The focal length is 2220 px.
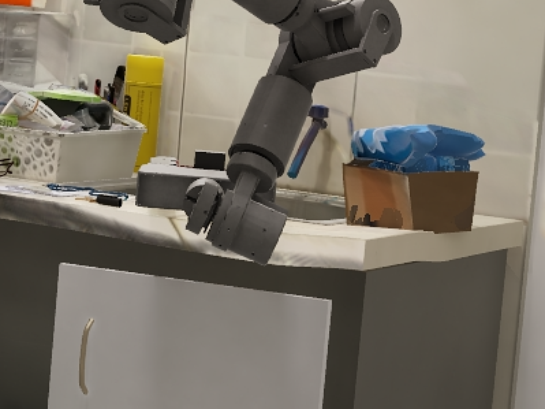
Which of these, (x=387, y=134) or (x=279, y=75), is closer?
(x=279, y=75)

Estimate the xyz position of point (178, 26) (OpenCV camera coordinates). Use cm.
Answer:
(-10.6, -20.0, 249.5)

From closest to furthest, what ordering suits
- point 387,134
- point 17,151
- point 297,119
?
1. point 297,119
2. point 387,134
3. point 17,151

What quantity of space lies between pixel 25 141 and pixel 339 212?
504 millimetres

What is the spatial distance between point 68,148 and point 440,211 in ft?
1.932

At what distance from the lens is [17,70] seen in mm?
3645

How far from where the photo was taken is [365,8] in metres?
2.655

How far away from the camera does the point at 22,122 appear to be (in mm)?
3319

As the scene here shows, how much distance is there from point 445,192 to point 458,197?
3.2cm

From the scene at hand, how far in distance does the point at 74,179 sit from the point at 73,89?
20.8cm

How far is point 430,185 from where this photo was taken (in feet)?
10.026

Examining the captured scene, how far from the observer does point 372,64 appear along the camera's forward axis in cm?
264.9

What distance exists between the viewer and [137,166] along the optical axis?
3597 millimetres

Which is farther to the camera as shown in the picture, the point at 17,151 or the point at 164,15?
the point at 17,151

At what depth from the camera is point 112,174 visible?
3447 millimetres

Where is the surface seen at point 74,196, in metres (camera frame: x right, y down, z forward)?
(-0.280, -0.012, 3.132)

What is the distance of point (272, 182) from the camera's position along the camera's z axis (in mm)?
2652
